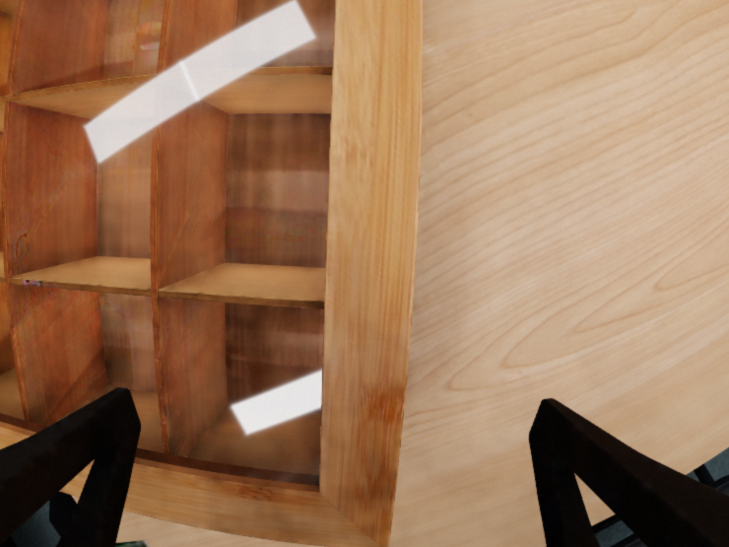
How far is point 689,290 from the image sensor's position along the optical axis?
0.670 feet

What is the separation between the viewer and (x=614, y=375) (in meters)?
0.213

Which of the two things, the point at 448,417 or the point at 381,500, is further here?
the point at 448,417

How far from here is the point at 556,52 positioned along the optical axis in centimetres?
19.0

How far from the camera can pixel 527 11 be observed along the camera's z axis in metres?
0.187

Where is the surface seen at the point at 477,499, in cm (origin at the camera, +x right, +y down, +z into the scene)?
(6.1, 12.0, 22.7)

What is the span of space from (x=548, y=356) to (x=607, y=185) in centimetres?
8.6

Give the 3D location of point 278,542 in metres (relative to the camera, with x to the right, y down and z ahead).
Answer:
(-0.048, 0.155, 0.238)

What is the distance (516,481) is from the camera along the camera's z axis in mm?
224

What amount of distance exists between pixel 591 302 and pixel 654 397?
0.233 feet

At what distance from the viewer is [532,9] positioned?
18.7 centimetres

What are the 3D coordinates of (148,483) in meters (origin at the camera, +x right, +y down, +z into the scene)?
(-0.072, 0.072, 0.137)

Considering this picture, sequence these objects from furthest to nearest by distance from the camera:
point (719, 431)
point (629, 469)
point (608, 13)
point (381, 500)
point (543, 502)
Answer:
1. point (719, 431)
2. point (608, 13)
3. point (381, 500)
4. point (543, 502)
5. point (629, 469)

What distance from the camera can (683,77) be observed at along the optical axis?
18.7 centimetres

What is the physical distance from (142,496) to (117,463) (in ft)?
0.196

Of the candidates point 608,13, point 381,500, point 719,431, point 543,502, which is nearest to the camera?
point 543,502

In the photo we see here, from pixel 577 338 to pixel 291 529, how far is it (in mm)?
156

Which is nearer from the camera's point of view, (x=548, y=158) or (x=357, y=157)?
(x=357, y=157)

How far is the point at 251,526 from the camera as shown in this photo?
13.7 cm

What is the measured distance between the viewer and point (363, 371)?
0.414ft

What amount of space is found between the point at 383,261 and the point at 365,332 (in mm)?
20

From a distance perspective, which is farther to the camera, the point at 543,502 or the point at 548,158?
the point at 548,158

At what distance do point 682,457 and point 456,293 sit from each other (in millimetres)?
177
